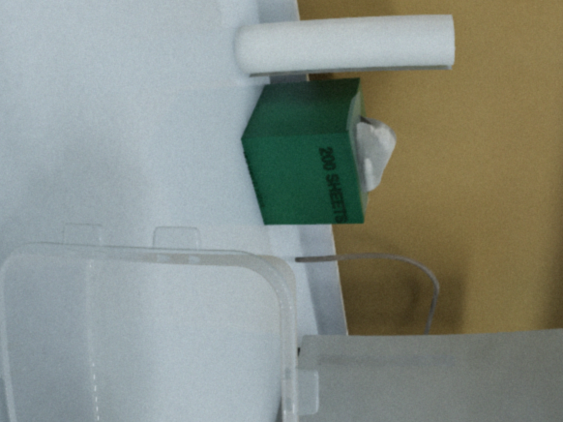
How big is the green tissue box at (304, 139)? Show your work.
Real size: about 16.1 cm
Edges: (302, 81), (307, 224)
Size in pixels = sqrt((307 - 302)^2 + (224 - 81)^2) = 143 px
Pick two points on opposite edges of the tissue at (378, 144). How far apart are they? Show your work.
Real size: about 7.1 cm
Edges: (378, 120), (378, 184)
Size in pixels = 184 - 120 = 64 px
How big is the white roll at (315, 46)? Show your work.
Real size: about 21.2 cm
Edges: (235, 49), (454, 41)
Size in pixels = sqrt((454 - 235)^2 + (49 - 41)^2) = 219 px
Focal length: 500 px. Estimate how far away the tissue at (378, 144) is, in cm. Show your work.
Distance from the camera = focal length * real size / size in pixels = 500 * 7.1 / 64 = 55.5 cm
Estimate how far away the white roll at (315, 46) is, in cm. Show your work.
Distance from the camera = focal length * real size / size in pixels = 500 * 21.2 / 219 = 48.4 cm
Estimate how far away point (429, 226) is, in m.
0.710
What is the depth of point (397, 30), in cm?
45.4
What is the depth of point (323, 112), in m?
0.509
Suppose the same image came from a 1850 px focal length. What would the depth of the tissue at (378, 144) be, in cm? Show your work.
Distance from the camera = focal length * real size / size in pixels = 1850 * 7.1 / 64 = 205.2 cm
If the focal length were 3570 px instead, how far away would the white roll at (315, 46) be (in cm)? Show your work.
Distance from the camera = focal length * real size / size in pixels = 3570 * 21.2 / 219 = 345.6 cm
